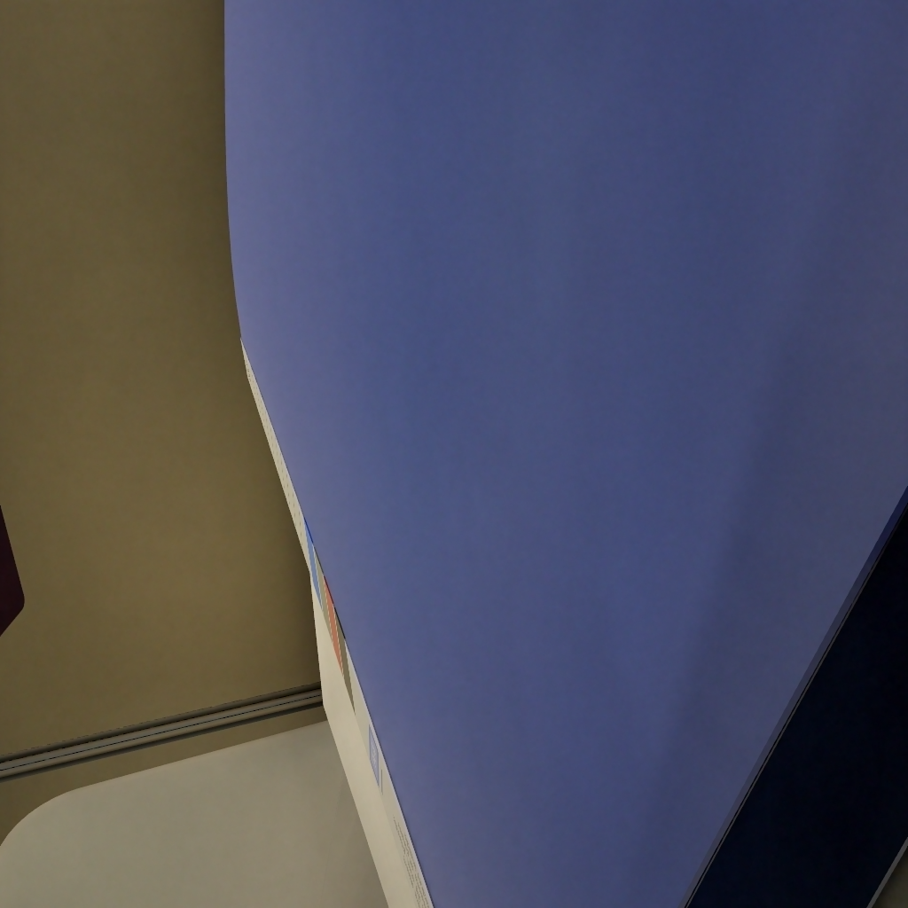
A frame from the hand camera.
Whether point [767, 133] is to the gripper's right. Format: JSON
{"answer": true}

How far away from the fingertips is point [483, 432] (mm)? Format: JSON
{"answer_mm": 45}

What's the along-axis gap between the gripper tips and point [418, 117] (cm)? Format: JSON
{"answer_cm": 7.4}

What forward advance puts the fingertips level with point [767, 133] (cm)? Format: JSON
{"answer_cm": 0.6}

